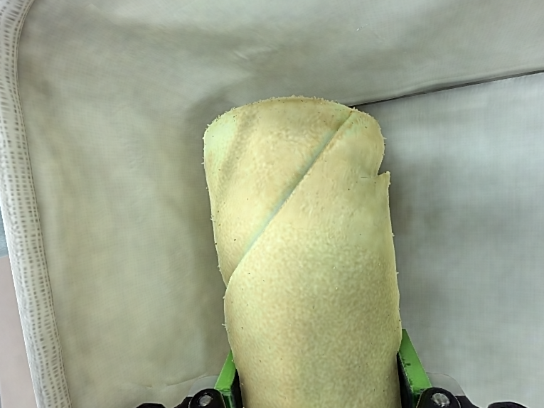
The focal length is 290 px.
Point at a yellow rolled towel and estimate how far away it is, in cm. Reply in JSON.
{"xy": [269, 213], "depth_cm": 10.6}
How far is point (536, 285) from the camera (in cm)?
15.2
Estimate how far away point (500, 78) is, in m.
0.144
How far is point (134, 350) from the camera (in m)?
0.123
